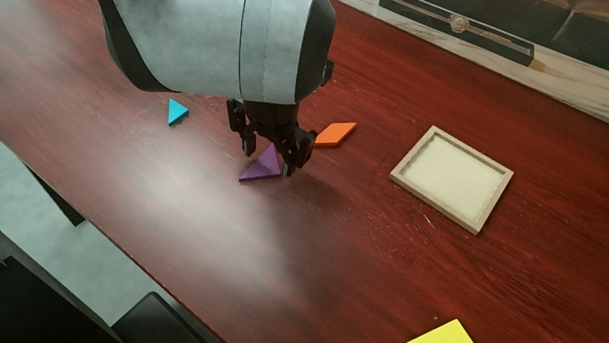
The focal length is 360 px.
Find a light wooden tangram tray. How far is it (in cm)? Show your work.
Location: (464, 187)
Edges: (412, 149), (494, 203)
Size in pixels = √((494 − 412)² + (203 − 149)²) = 98 px
Physical size ≈ 15.7 cm
Depth = focal length × physical size ÷ size in pixels = 360 × 15.7 ÷ 98 = 57.7 cm
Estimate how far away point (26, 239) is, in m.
1.221
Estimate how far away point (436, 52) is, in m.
0.853
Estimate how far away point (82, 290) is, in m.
1.139
